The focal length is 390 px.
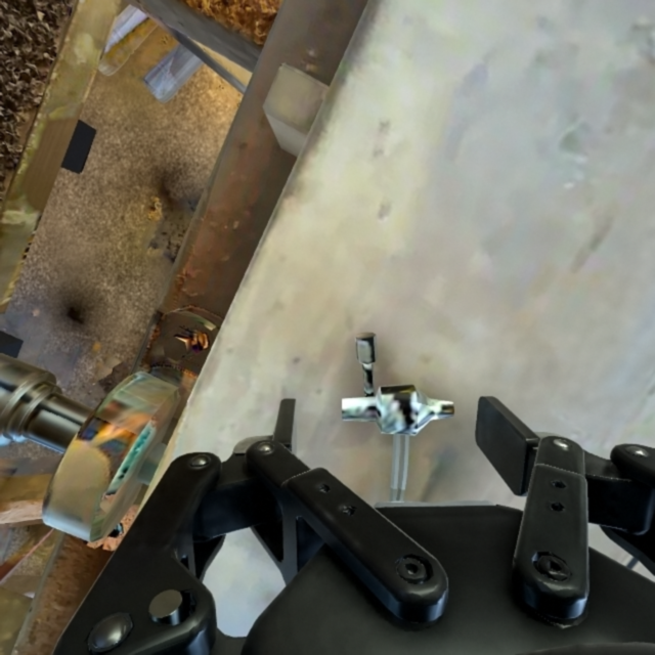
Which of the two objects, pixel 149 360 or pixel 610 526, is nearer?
pixel 610 526

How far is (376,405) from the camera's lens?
0.584 ft

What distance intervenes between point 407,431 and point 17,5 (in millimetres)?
346

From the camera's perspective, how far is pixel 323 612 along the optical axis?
0.07m

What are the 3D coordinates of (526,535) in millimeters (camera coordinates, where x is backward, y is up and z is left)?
(-76, -41, -39)

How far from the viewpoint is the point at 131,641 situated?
0.06 meters

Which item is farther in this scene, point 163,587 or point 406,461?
point 406,461

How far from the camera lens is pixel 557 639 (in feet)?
0.20

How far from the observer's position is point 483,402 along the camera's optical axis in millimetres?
156

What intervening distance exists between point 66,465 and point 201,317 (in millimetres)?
120

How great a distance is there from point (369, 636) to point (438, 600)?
1.3 centimetres

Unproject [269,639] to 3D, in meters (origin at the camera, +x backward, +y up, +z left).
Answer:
(-0.062, -0.050, 0.009)

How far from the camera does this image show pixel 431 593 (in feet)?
0.21

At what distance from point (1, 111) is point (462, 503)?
0.34m

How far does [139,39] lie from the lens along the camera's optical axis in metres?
0.87

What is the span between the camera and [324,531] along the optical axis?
0.08 meters

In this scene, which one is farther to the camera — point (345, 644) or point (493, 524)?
point (493, 524)
